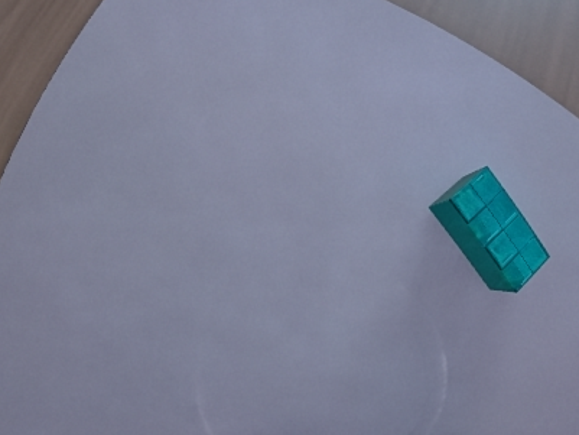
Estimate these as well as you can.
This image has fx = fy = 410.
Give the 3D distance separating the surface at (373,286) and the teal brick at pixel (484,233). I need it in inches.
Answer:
1.7
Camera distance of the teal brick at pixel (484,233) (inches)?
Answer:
4.9
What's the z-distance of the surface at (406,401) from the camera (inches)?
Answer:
5.4
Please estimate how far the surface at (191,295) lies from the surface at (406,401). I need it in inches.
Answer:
3.5
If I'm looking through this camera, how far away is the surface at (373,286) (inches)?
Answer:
5.6
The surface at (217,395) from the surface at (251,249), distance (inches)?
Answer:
2.1
